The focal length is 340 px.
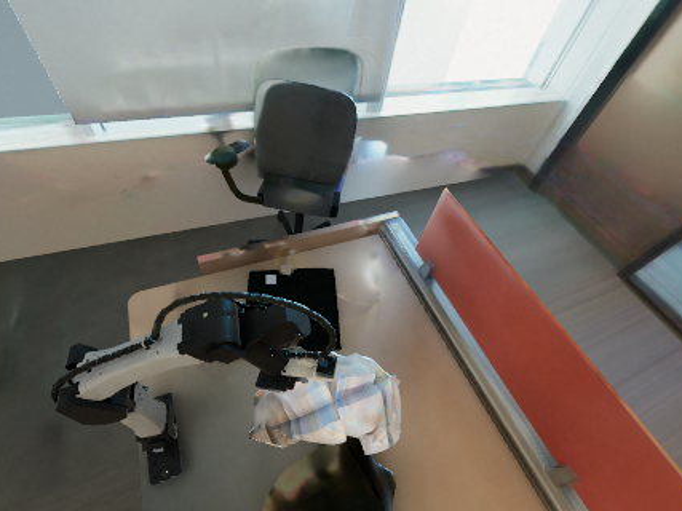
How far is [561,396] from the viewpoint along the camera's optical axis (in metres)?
0.82

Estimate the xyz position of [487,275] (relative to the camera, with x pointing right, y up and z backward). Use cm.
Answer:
(41.3, -5.6, -94.9)

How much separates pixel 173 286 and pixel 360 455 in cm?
78.8

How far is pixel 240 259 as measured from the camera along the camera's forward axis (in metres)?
1.21

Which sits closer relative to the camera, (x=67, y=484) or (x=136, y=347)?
(x=136, y=347)

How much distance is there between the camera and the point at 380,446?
71.1 cm

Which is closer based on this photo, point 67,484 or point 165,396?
point 165,396

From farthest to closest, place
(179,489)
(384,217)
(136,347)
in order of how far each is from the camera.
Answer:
(384,217)
(179,489)
(136,347)

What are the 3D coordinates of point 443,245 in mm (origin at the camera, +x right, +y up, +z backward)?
(334, 34, -1105)

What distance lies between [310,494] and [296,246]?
0.77 meters

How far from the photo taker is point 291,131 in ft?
4.84

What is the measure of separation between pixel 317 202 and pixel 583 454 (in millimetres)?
1345

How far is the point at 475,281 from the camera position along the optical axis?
3.297 feet

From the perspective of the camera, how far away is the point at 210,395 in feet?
3.13

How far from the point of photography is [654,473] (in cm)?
65.7

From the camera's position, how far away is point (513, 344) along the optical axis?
0.92 metres

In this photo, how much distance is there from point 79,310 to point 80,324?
0.09m
